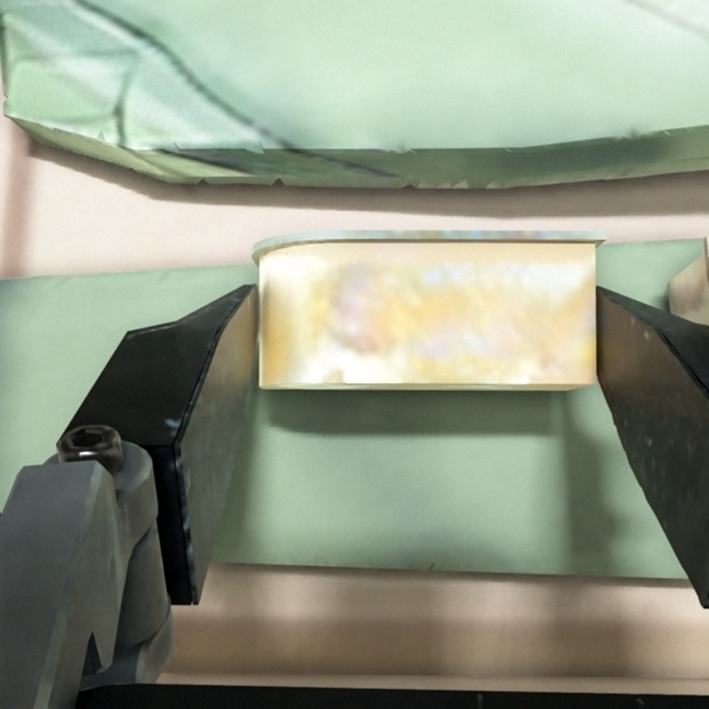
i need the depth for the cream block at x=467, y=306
About 4.9 in.
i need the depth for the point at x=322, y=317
About 4.9 in.
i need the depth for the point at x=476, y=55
About 6.0 in.
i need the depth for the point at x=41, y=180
About 7.1 in.
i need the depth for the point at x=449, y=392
About 6.0 in.
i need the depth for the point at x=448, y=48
About 6.1 in.
